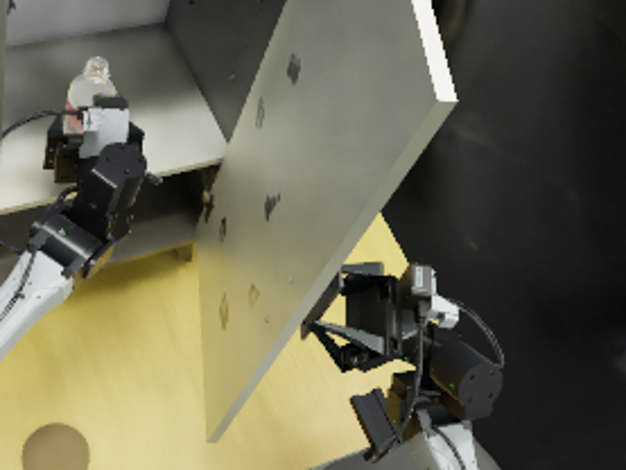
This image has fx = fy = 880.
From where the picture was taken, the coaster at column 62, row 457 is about 1.32m away.
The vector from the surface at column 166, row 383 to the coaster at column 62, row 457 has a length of 0.21m.
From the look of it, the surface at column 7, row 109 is 1.21m from the camera.
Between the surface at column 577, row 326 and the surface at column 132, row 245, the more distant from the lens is the surface at column 577, row 326.
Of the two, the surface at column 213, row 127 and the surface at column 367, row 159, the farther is the surface at column 213, row 127.
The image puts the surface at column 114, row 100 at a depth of 1.04m.
